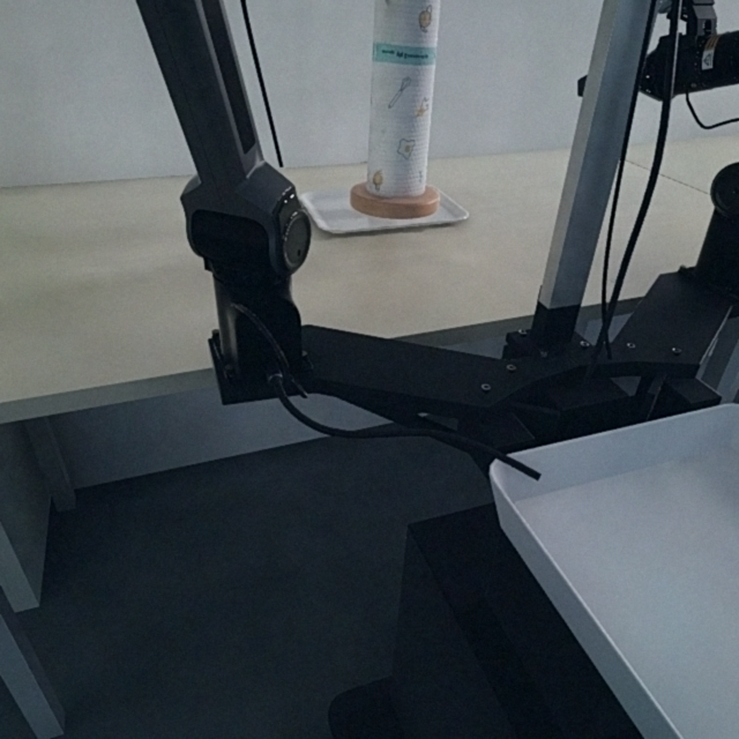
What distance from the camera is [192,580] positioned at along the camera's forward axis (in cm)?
130.3

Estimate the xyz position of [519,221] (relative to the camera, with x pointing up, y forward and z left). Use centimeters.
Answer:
(25.4, 103.8, -25.6)

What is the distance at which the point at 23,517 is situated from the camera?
123.9 cm

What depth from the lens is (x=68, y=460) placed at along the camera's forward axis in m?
1.459

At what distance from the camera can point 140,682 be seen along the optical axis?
111.8cm

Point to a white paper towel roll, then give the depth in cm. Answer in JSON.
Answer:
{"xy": [397, 144], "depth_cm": 80.3}

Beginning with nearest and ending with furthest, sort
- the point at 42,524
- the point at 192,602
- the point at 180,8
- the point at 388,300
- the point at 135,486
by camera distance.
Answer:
1. the point at 180,8
2. the point at 388,300
3. the point at 192,602
4. the point at 42,524
5. the point at 135,486

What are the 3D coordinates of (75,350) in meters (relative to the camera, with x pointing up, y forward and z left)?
(0.021, 0.670, 0.324)

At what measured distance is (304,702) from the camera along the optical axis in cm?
109.7

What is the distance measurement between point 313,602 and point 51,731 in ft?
1.644

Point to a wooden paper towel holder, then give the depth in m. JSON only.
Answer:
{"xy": [420, 209], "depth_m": 0.832}

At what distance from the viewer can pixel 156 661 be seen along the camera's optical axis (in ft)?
3.784

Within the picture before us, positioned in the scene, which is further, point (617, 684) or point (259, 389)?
point (259, 389)

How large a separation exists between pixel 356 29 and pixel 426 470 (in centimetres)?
103.2

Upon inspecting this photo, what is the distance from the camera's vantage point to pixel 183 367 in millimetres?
648

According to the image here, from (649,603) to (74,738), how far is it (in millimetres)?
1029

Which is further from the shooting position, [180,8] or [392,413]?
[392,413]

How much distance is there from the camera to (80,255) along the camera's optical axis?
2.864ft

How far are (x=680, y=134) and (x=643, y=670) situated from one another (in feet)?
4.985
